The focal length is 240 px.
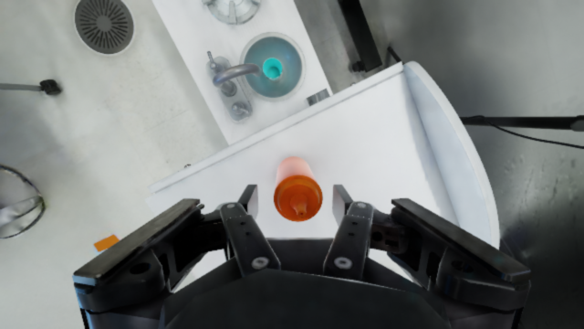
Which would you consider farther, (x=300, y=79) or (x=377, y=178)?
(x=300, y=79)

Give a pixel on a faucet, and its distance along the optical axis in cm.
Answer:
(220, 78), 44.0 cm

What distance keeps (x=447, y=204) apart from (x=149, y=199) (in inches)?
12.89

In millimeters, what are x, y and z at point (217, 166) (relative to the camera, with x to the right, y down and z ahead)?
(-78, 2, 248)

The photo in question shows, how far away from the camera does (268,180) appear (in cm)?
25.3

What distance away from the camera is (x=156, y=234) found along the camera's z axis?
0.091 meters

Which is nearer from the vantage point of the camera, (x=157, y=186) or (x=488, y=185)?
(x=488, y=185)

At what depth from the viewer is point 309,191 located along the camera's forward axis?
0.524ft

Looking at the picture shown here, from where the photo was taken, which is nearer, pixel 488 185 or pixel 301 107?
pixel 488 185

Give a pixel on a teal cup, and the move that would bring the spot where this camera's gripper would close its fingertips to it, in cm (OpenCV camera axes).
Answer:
[276,65], offset (-4.4, -28.7, 45.2)

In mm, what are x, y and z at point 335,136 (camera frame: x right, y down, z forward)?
(45, -29, 246)

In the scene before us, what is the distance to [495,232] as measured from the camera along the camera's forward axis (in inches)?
8.75

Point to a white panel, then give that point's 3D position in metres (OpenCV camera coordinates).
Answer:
(469, 172), at (0.159, 0.007, 0.211)

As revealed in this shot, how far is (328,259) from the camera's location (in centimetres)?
7.6

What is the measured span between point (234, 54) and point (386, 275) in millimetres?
613

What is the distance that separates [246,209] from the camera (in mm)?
134

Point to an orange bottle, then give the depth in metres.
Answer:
[297,175], 0.166 metres

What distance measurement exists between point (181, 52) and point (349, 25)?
65.4 centimetres

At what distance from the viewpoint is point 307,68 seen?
59.2 cm

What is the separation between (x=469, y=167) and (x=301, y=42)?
1.634ft

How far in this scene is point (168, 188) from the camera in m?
0.251
